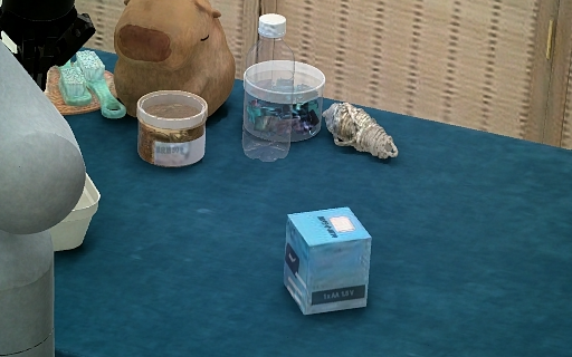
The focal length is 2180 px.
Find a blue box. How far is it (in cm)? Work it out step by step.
Pixel: (323, 272)
Edges: (327, 209), (327, 311)
Size in the image = 311 - 209 = 102 px
Physical size ~ 11.0 cm
Depth = focal length * physical size / size in the image = 2180 * 11.0 / 102 = 235.1 cm
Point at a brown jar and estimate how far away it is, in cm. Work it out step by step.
Pixel: (171, 145)
Edges: (137, 143), (204, 144)
Size in the image = sqrt((204 - 137)**2 + (144 - 143)**2) = 67 px
Physical size ~ 8.0 cm
Depth = focal length * physical size / size in the image = 2180 * 8.0 / 67 = 260.3 cm
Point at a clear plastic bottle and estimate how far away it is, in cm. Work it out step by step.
Pixel: (267, 106)
Edges: (264, 161), (271, 37)
Size in the image = sqrt((271 - 264)**2 + (161 - 37)**2) = 124 px
Physical size ~ 15.4 cm
Depth = focal length * physical size / size in the image = 2180 * 15.4 / 124 = 270.7 cm
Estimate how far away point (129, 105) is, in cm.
270.2
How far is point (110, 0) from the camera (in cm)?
344.2
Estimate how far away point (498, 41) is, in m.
3.157
